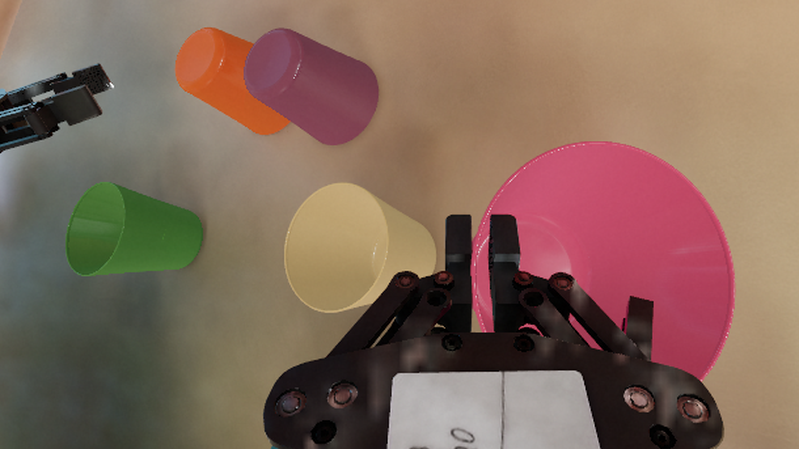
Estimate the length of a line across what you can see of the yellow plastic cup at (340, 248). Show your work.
Physical span: about 8.5 cm
Endpoints: (287, 275), (408, 215)
Apparent span = sqrt((408 - 287)^2 + (275 - 215)^2) = 135 px
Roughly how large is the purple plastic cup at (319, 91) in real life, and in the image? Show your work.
Physical span: about 10.5 cm
Endpoints: (247, 55), (371, 117)
Apparent span = sqrt((371 - 247)^2 + (117 - 55)^2) = 139 px
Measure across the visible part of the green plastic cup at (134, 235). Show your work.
Physical span: about 6.9 cm
Endpoints: (134, 191), (134, 272)
Apparent span = 272 - 191 = 81 px
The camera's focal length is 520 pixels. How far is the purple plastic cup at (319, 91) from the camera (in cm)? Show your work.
Distance = focal length * physical span / apparent span = 520 * 10.5 / 139 = 39.3 cm
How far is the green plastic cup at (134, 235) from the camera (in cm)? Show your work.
Distance = focal length * physical span / apparent span = 520 * 6.9 / 81 = 44.3 cm
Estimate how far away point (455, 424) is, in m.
0.100
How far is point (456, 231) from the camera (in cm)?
15.2
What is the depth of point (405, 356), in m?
0.112
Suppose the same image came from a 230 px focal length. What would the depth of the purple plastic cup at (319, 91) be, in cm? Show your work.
Distance = focal length * physical span / apparent span = 230 * 10.5 / 139 = 17.4 cm
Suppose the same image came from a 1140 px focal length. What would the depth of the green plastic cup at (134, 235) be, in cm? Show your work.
Distance = focal length * physical span / apparent span = 1140 * 6.9 / 81 = 97.1 cm
